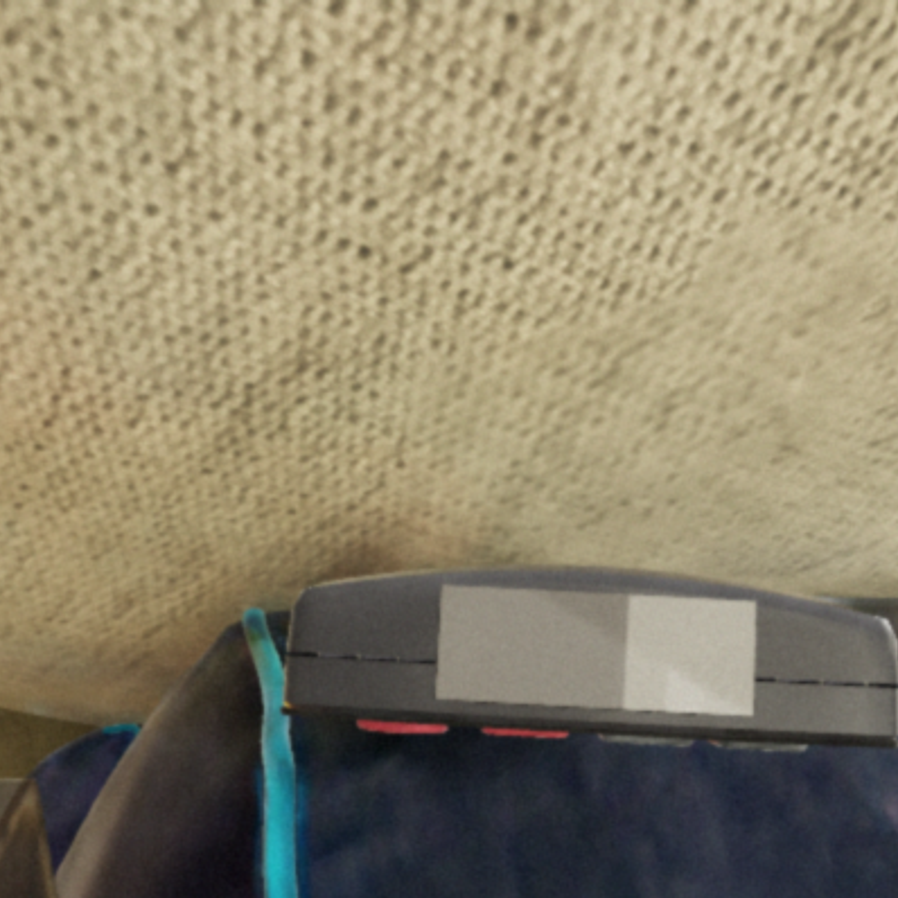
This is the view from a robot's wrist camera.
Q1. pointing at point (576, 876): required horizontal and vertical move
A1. Approximately 0.4 in to the right and 1.9 in down.

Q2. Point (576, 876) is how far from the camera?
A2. That's 6.7 in.

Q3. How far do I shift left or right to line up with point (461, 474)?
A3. Looks like 0.3 in to the left.

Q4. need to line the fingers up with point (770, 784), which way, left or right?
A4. I'd say right.

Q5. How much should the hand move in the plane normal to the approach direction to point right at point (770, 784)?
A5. The in-plane displacement from the gripper axis to point (770, 784) amounts to 1.7 in to the right and 1.9 in down.

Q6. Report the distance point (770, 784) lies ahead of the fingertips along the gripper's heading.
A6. 2.6 in along the approach axis.

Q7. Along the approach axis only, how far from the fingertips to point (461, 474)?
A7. 3.4 in.

